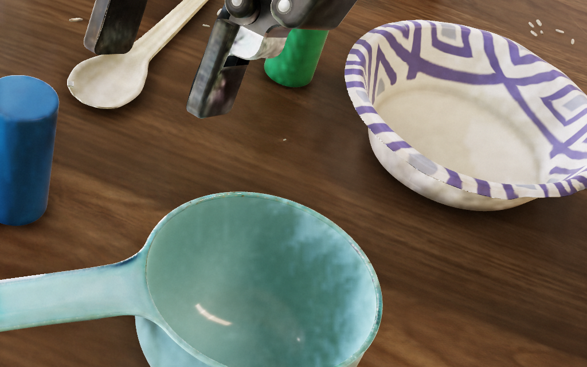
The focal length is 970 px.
Operator: How long would a straight line from the spot at (176, 180) to the patterned white bowl @ (498, 135) be?
Robot: 200 millimeters.
Operator: From this vantage point, how far off is the wooden spoon @ (112, 82)?
Robot: 508 millimeters.
Operator: Which is farther away in this picture, the patterned white bowl @ (498, 135) or the spot at (61, 164)?
Robot: The patterned white bowl @ (498, 135).
Operator: Find out if the spot at (475, 26) is farther than 260 millimeters from the camera
Robot: Yes.
Operator: Please compute the straight-line distance between the spot at (475, 26) and the wooden spoon @ (112, 82).
Robot: 264 millimeters.
Operator: From the spot at (61, 164), how far is the spot at (388, 354)?
Robot: 175 millimeters.
Operator: I'd like to know the distance between the spot at (521, 163) and the spot at (11, 306).
Robot: 317 millimeters.
Operator: Check: the spot at (521, 163) nearer than 1000 millimeters to camera?
Robot: Yes.
